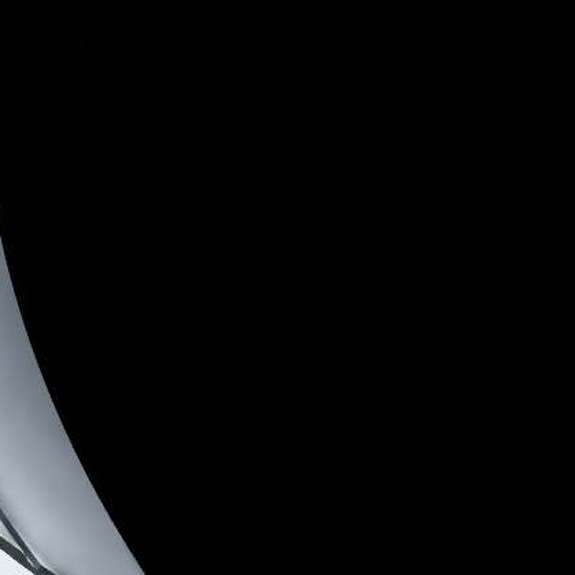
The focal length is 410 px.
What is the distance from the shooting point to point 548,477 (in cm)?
25.4

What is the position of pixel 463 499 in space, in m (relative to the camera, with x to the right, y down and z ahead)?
(0.146, 0.175, 0.291)

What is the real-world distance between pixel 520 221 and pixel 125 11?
0.35m

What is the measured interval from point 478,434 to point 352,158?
0.713 feet

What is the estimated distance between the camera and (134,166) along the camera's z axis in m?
0.33

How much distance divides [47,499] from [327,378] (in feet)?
2.90

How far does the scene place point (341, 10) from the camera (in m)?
0.23

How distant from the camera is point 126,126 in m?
0.32

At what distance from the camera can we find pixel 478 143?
0.22m

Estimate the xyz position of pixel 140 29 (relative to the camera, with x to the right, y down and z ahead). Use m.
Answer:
(-0.126, -0.217, 0.288)

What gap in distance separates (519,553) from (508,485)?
0.10 metres

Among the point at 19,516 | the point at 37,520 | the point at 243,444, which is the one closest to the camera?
the point at 243,444

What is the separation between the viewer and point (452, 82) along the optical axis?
0.711ft

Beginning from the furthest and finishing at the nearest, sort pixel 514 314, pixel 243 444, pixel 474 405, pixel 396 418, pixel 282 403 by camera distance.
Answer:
1. pixel 243 444
2. pixel 282 403
3. pixel 396 418
4. pixel 474 405
5. pixel 514 314

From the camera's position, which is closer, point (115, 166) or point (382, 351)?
point (382, 351)

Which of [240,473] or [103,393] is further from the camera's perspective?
[103,393]

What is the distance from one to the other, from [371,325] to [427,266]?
2.29 inches

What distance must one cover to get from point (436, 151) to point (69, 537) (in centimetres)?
113.7

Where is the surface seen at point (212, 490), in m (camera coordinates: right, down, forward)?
(-0.088, 0.219, 0.413)

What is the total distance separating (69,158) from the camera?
0.35 metres

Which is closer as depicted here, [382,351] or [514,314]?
[514,314]

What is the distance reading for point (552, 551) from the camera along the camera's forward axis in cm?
26.6

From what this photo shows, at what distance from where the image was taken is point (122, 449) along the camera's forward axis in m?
0.46
